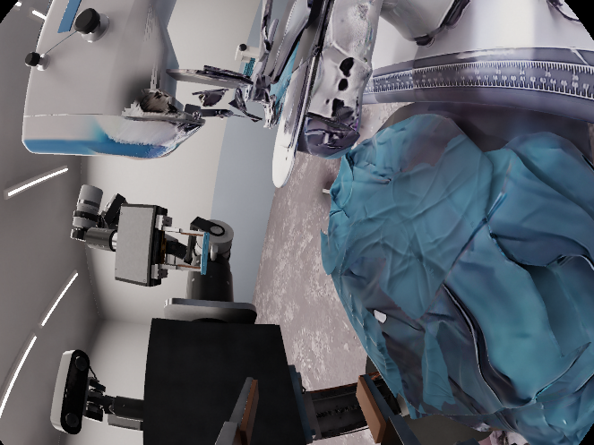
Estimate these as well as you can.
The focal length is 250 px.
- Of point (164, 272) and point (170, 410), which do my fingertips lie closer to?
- point (170, 410)
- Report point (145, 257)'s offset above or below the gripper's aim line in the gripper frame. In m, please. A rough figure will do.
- up 0.05 metres
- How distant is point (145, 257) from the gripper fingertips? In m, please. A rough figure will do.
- approx. 0.36 metres
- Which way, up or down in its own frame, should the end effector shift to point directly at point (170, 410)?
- down
